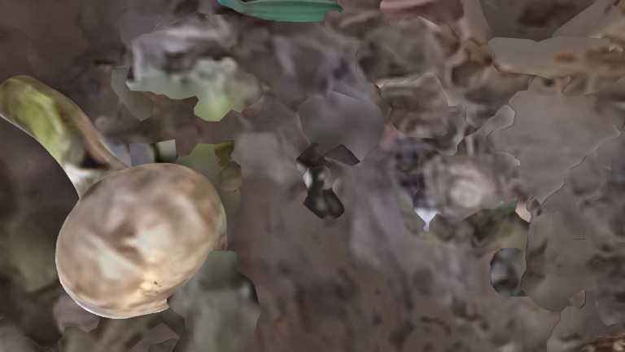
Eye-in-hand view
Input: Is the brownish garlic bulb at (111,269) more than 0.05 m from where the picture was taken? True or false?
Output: true
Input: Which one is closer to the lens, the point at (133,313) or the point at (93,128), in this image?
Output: point at (133,313)
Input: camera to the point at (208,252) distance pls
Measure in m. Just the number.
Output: 0.123
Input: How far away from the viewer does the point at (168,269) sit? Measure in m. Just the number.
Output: 0.114
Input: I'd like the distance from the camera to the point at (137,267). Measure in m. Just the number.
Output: 0.109
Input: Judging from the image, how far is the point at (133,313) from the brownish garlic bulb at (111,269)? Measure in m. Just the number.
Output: 0.019
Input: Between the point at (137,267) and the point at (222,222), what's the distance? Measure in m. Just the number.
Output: 0.028
